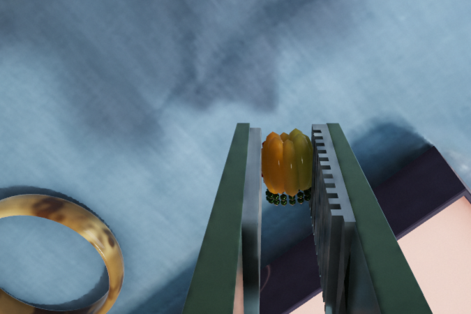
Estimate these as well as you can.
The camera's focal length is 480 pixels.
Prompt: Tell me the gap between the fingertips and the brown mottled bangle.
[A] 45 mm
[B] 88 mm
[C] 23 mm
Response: B

